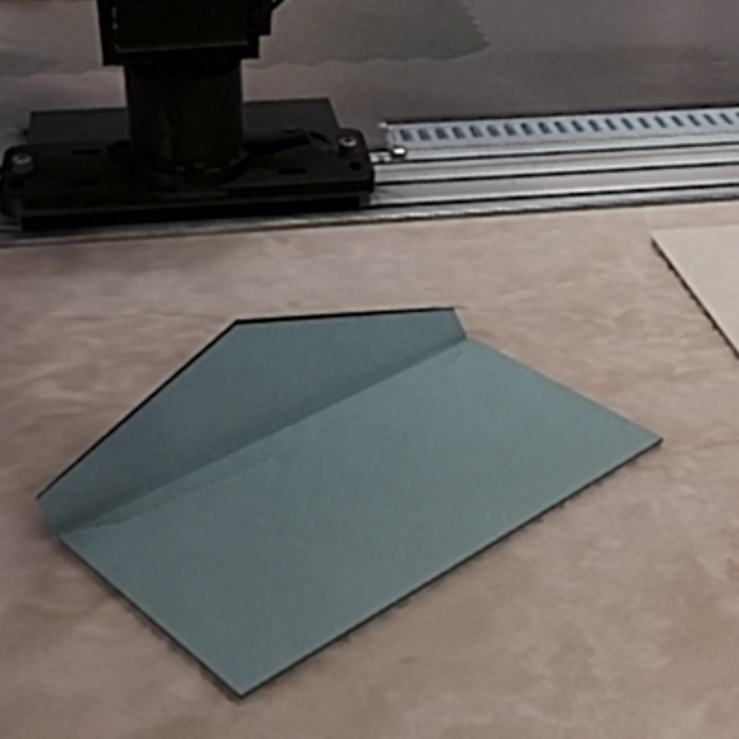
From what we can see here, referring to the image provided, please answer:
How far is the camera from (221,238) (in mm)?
754

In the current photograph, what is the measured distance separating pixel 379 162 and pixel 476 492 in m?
0.344

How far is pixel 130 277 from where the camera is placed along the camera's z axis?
716 millimetres

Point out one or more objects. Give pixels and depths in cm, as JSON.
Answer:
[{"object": "blue envelope", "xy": [294, 517], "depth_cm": 54.3}]

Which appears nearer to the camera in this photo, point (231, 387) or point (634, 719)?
point (634, 719)

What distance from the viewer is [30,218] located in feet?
2.512

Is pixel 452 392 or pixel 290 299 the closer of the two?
pixel 452 392

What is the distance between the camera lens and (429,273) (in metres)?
0.721

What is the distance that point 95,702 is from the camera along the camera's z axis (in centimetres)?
46.6

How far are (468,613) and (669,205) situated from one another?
0.374m

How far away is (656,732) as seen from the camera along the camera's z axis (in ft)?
1.488

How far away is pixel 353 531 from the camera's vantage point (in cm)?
53.5

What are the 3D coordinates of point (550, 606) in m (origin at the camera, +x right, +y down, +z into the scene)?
(0.064, 0.084, 0.505)

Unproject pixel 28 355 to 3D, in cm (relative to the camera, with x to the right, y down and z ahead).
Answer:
(-15.4, -0.6, 65.1)

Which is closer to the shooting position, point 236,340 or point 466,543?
point 466,543

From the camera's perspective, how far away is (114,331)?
0.670 m

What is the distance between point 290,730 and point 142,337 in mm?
260

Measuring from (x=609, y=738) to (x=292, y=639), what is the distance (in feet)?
0.362
